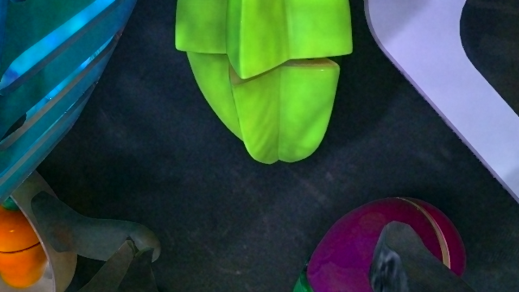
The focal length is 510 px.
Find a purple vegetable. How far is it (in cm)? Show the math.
Position in the image: (446, 238)
Edge pixels: (414, 198), (465, 265)
Apparent span = √((465 - 414)² + (265 - 198)²) = 84 px
True span ≈ 2.6 cm
Distance from the camera = focal length · true span / apparent span = 510 · 2.6 / 84 = 15.8 cm
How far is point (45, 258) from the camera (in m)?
0.302
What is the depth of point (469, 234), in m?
0.178
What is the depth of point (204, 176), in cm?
23.1
